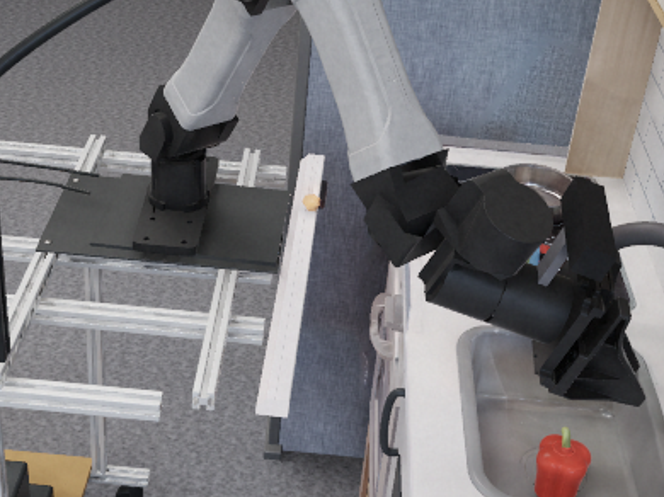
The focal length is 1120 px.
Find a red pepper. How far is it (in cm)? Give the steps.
Pixel: (567, 455)
Edges: (536, 462), (588, 466)
Span in pixels = sqrt((588 - 536)^2 + (466 - 462)^2) = 52 px
Physical span: about 4.5 cm
Depth = focal length * physical span / span in pixels = 1120 * 4.5 / 52 = 96.9 cm
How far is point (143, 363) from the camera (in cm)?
202.2
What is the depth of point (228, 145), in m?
2.736
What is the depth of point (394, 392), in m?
1.130
